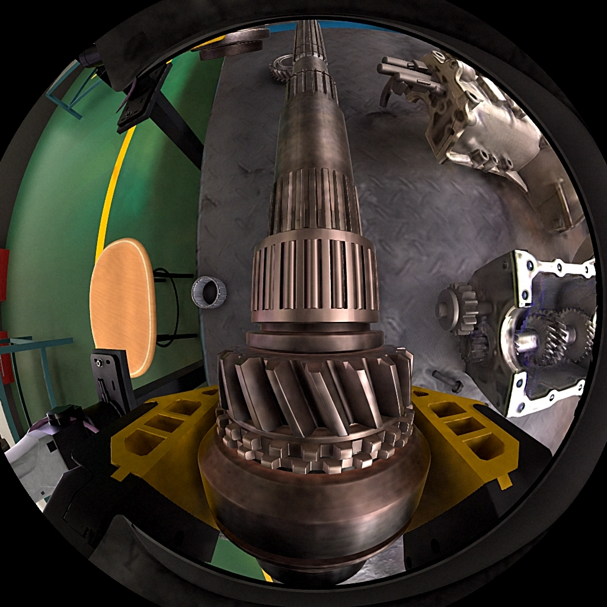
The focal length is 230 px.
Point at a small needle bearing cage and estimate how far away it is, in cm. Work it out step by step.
Location: (196, 299)
Endpoints: (209, 276), (209, 308)
Apparent size = 308 - 276 = 32 px
Physical size ≈ 3.1 cm
Distance = focal length · physical size / apparent size = 230 · 3.1 / 32 = 22.3 cm
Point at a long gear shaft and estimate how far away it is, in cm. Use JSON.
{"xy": [315, 378], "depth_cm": 3.8}
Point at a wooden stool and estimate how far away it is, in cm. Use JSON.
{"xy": [125, 257], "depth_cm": 54.0}
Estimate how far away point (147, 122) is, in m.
1.02
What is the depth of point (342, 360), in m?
0.04
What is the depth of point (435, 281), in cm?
21.9
